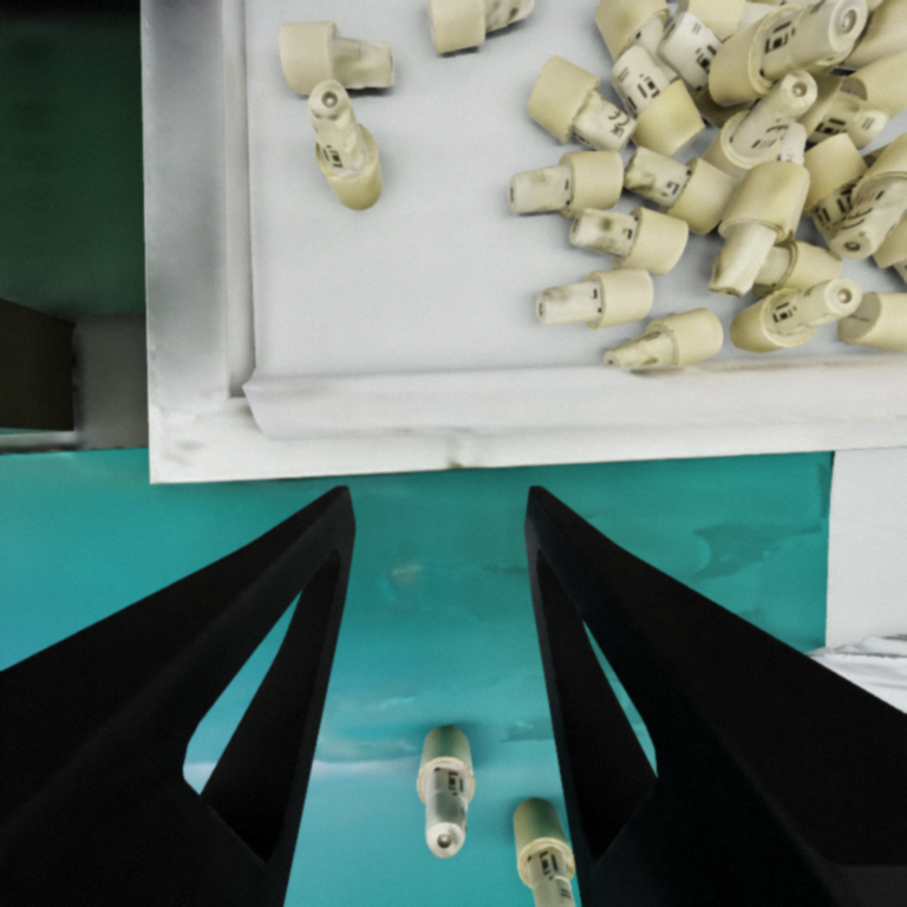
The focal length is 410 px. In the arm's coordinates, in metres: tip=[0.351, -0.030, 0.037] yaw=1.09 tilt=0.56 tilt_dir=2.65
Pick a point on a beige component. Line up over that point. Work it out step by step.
Beige component: at (762, 194)
Spot straight below the gripper: (444, 478)
Offset right in the picture ≈ 0.105 m
Offset up in the picture ≈ 0.098 m
Picture right, in the arm's axes = (cos(yaw), sin(yaw)) = (cos(1.09), sin(1.09)) = (0.462, 0.887)
Picture up, in the arm's axes = (-sin(yaw), cos(yaw)) = (-0.887, 0.462)
Move = offset right × picture right + offset up × picture up = 0.105 × (0.462, 0.887) + 0.098 × (-0.887, 0.462) = (-0.038, 0.138) m
Target = tip + move = (0.351, -0.030) + (-0.038, 0.138) = (0.313, 0.108) m
Length of the move = √((-0.038)² + 0.138²) = 0.143 m
Lined up to begin with (within 0.02 m)? 0.143 ≥ 0.02, so no
